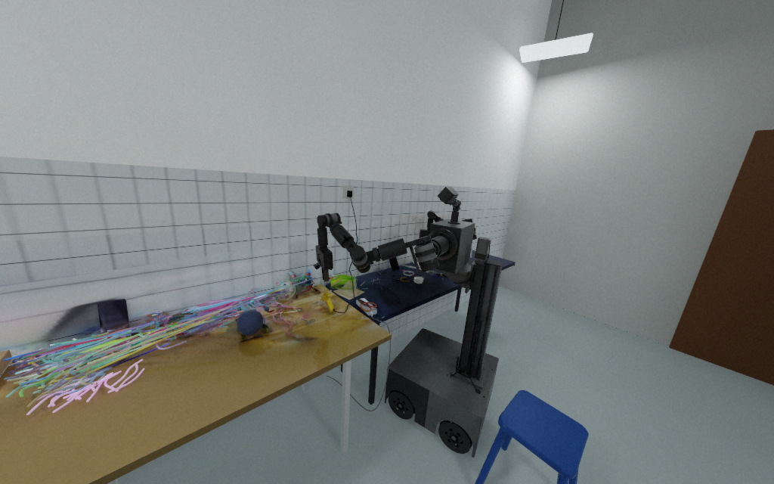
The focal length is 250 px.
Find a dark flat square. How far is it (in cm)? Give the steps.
Location: (114, 308)
Endpoints: (111, 301), (115, 331)
Size in the image = √((115 - 111)² + (331 - 301)²) = 30 px
True size ≈ 12.6 cm
Distance from the camera = focal length × true size / size in the image = 250 × 12.6 / 30 = 105.0 cm
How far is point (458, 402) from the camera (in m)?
1.318
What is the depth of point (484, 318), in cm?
137.7
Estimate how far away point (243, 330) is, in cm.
104.8
